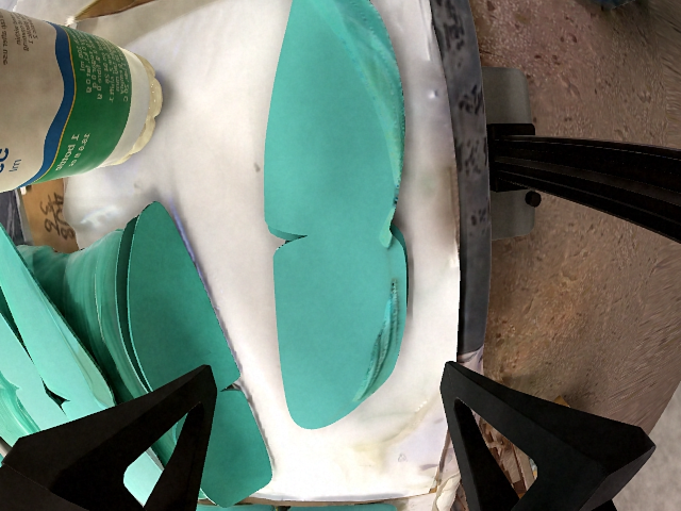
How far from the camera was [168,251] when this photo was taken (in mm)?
153

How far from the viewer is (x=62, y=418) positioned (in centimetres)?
15.2

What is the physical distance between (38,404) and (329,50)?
31.7cm

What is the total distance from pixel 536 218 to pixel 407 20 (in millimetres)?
1073

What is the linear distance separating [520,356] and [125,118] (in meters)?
1.473

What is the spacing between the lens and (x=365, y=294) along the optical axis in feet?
0.532

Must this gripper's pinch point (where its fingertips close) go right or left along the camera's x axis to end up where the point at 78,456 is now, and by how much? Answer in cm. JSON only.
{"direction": "left", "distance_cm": 4.4}

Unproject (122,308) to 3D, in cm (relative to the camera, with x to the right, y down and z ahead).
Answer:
(-11.4, 2.8, 13.7)

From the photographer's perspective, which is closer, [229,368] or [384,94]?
[384,94]

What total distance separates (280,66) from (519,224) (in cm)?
82.2

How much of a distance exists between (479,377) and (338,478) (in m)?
0.234

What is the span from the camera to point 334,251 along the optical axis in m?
0.154

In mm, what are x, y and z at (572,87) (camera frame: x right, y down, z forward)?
(832, -600, 802)

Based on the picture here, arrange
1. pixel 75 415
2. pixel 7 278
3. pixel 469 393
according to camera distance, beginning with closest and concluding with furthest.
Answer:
pixel 469 393, pixel 7 278, pixel 75 415

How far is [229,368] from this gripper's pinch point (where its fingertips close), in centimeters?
10.9

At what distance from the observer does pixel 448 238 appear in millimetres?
164

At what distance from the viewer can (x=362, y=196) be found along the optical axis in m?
0.145

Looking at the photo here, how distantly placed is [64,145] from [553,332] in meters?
1.538

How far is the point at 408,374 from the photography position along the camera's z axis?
0.196 m

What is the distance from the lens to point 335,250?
154mm

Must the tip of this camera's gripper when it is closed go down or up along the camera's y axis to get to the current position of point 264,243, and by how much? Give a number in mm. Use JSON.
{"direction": "up", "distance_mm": 52}

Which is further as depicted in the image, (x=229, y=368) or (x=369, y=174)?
(x=229, y=368)

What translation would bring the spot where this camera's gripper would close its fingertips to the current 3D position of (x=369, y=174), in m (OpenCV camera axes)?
(0.018, -0.083, 0.033)

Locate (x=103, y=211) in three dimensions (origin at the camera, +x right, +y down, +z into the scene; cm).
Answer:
(-14.0, -2.6, 14.9)

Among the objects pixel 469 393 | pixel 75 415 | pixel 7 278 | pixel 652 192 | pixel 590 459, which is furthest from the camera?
pixel 652 192

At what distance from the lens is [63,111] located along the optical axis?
66 millimetres

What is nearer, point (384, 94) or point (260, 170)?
point (384, 94)
